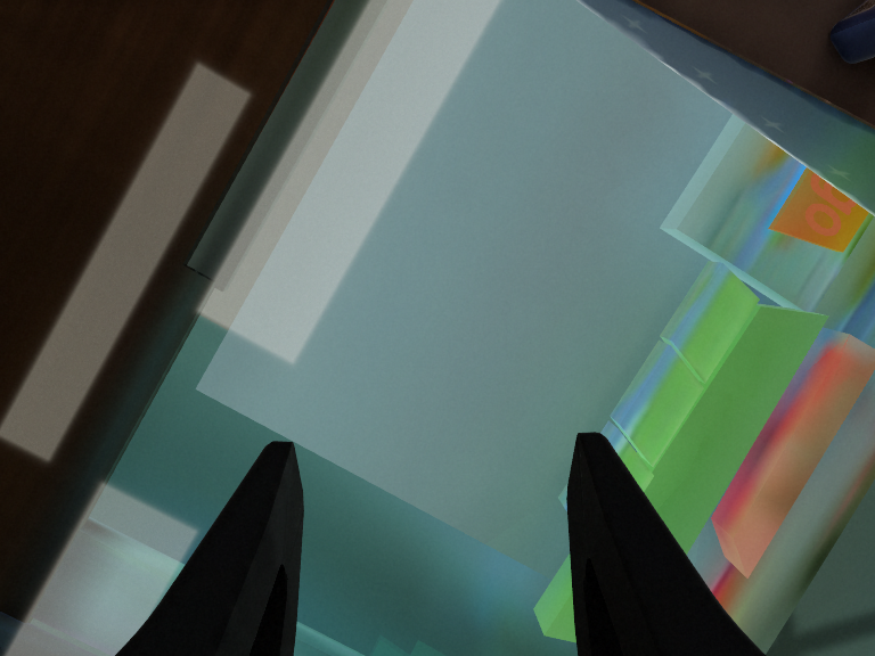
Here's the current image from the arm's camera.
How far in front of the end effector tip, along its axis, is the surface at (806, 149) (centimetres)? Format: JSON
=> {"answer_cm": 12.1}
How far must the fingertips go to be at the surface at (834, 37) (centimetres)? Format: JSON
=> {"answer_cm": 18.1}
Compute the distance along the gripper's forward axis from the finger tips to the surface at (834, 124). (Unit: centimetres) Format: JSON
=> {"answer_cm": 9.9}
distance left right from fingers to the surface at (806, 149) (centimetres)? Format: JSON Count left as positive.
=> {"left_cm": -9.5}
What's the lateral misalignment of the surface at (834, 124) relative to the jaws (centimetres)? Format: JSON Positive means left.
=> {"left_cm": -8.9}
